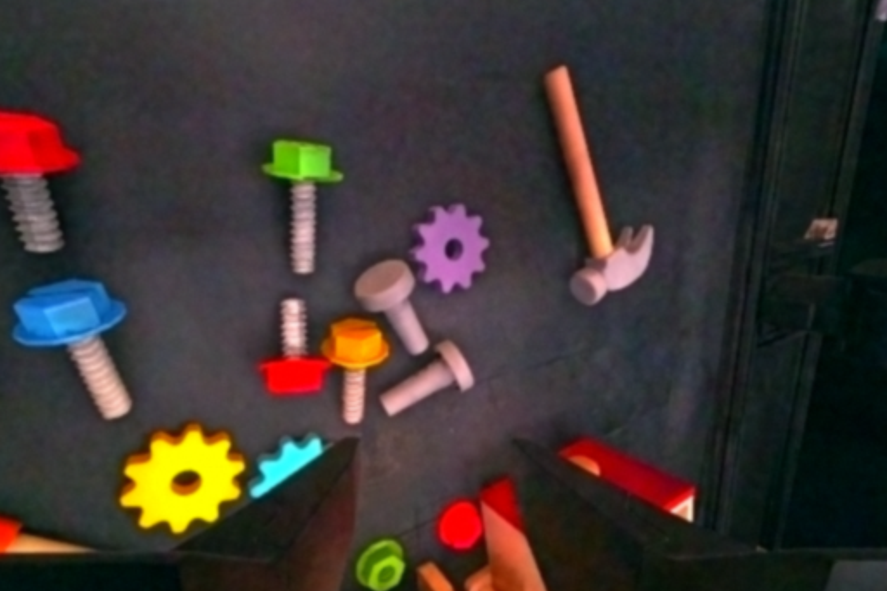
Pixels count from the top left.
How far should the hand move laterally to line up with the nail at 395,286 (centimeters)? Left: 1.2 centimeters.
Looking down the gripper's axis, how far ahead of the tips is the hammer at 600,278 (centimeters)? 19.6 centimeters.
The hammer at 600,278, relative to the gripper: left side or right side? Right.
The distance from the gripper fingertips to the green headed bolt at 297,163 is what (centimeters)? 14.1 centimeters.
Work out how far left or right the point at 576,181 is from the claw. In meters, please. Right: 0.111 meters.
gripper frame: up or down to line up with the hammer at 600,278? Up.
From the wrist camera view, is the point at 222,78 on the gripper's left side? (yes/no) Yes.
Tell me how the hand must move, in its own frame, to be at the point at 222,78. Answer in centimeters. Left: 8.9 centimeters; up: 12.5 centimeters; forward: 11.6 centimeters.
